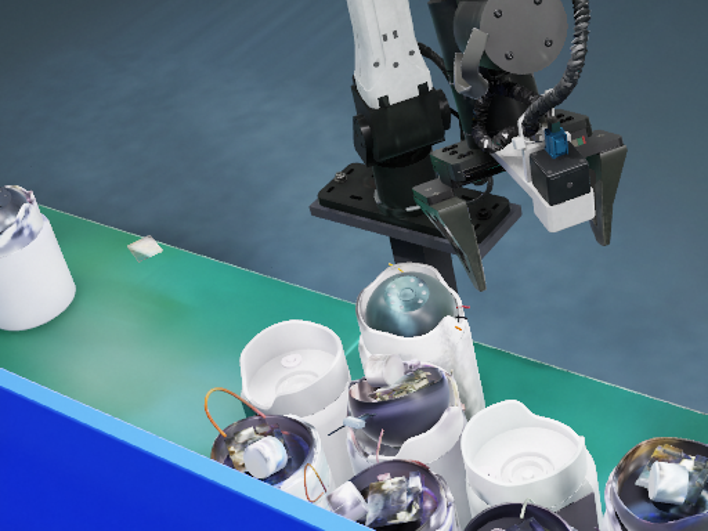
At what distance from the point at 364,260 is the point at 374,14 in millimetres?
1428

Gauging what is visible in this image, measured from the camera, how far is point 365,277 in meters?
2.52

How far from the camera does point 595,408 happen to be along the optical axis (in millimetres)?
1070

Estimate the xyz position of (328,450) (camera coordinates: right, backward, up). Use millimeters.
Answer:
(-20, -1015, -144)

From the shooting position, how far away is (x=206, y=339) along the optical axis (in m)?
1.24

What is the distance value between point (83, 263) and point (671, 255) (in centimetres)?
132.5

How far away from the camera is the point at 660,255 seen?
7.852ft

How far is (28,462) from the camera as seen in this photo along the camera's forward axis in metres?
0.62

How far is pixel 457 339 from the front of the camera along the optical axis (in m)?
1.03

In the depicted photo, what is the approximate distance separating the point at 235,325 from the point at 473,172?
1.419ft

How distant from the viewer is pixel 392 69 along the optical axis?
3.871ft

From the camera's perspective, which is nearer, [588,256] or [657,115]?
[588,256]

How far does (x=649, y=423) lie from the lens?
41.13 inches

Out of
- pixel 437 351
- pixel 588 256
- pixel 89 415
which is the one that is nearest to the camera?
pixel 89 415

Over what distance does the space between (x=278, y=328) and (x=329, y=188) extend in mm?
347

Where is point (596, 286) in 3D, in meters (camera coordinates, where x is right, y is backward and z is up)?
(0.439, -2.358, -0.039)

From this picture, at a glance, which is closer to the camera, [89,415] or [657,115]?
[89,415]
